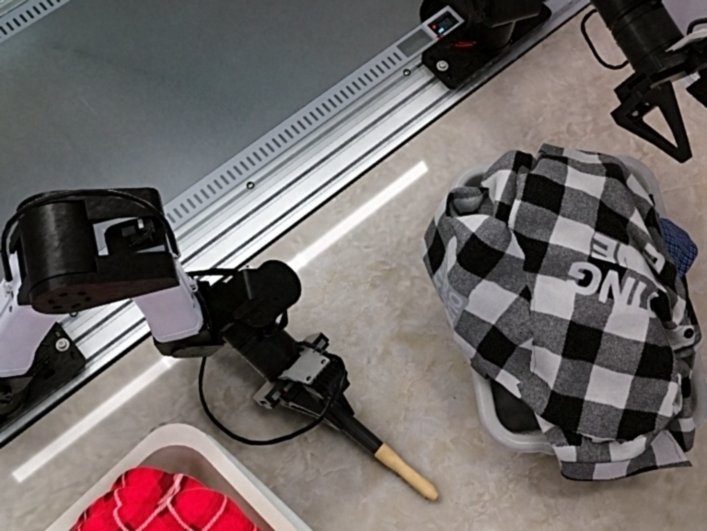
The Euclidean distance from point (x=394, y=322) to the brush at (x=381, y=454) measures 17.2cm.
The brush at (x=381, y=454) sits 111.6cm from the camera.
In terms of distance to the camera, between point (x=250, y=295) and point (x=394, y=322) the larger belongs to point (x=394, y=322).
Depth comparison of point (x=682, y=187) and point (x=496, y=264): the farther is point (x=682, y=187).
